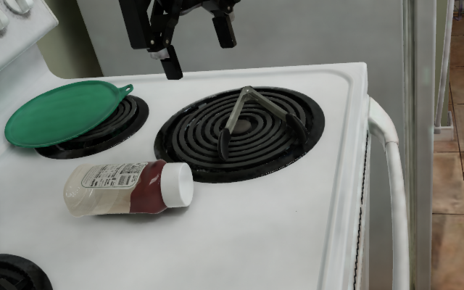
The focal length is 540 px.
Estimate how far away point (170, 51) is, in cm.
56.8
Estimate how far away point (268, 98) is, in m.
0.813
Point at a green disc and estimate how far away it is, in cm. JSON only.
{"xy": [75, 112], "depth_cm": 88.2}
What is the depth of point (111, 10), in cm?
117.5
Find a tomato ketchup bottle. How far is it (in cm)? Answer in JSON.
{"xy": [102, 193], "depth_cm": 63.4}
